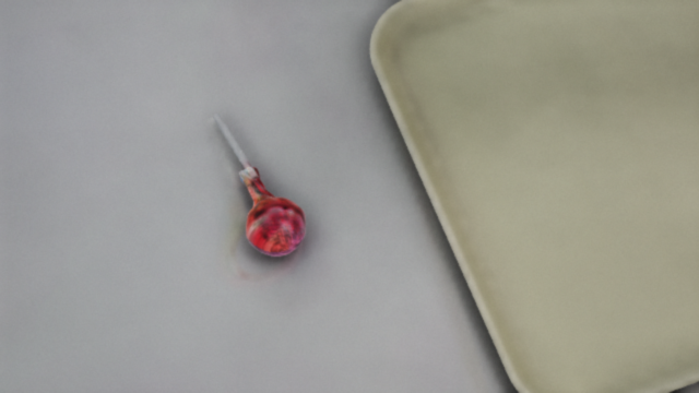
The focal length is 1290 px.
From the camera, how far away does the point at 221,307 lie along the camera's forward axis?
1.845ft

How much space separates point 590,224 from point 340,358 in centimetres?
13.1

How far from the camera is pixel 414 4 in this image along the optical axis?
61.7 cm

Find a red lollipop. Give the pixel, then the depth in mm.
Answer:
(269, 228), 555 mm

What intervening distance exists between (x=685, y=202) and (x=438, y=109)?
0.399 feet

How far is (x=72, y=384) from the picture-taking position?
0.544m

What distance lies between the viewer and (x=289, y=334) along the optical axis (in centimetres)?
55.9

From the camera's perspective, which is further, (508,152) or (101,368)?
(508,152)

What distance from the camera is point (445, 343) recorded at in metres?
0.563

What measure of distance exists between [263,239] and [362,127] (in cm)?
8.1

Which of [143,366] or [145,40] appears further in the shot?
[145,40]

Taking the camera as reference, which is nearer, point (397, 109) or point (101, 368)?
point (101, 368)

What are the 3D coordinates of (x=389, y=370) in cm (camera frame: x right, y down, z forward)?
(1.7, 7.5, 55.6)

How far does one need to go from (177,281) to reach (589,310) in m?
0.182

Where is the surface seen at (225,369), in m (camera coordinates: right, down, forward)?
(-0.053, 0.074, 0.551)

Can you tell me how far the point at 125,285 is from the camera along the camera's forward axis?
0.563 m

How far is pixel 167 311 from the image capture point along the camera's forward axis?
22.05 inches

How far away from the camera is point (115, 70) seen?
1.987ft
